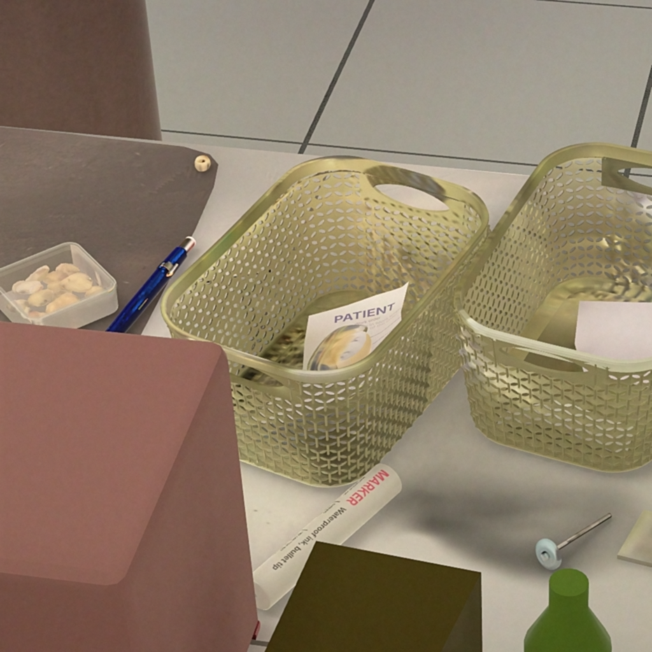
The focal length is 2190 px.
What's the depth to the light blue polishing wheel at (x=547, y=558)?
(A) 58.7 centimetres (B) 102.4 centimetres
(B)
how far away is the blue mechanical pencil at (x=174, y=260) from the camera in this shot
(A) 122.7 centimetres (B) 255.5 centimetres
(A)
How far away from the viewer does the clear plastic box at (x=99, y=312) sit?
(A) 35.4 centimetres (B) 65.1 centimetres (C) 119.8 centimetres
(C)
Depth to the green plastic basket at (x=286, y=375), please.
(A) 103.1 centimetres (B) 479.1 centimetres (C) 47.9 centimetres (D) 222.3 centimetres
(A)
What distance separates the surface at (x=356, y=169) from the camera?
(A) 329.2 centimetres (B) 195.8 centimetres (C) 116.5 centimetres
(C)
